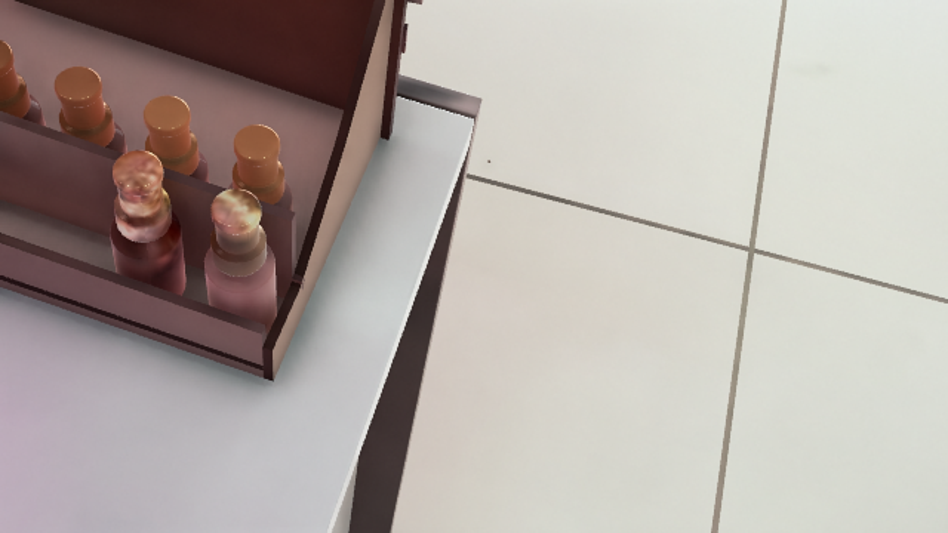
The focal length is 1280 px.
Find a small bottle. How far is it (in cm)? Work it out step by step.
Location: (141, 202)
Opposite edges: (111, 227), (179, 221)
Apparent span = √((179 - 111)² + (227 - 221)²) = 68 px
Actual span ≈ 1.8 cm
Depth = focal length × actual span / apparent span = 1280 × 1.8 / 68 = 33.9 cm
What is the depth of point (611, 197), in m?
1.383
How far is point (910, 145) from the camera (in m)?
1.476
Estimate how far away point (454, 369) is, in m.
1.250
